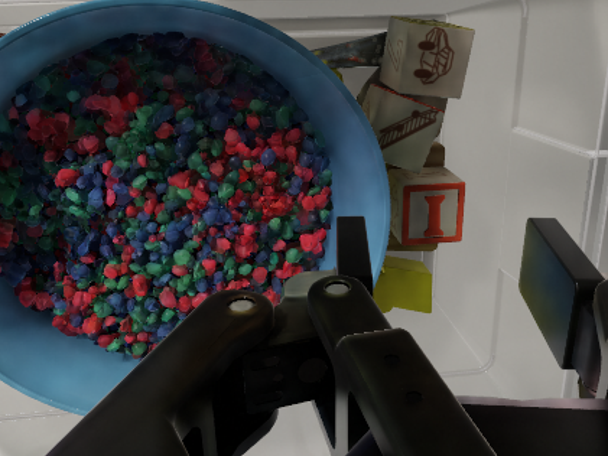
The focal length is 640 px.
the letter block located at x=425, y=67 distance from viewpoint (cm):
27.6
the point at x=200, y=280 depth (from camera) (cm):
26.9
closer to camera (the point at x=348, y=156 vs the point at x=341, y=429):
point at x=341, y=429
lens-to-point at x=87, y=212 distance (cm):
25.8
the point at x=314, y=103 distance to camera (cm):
25.3
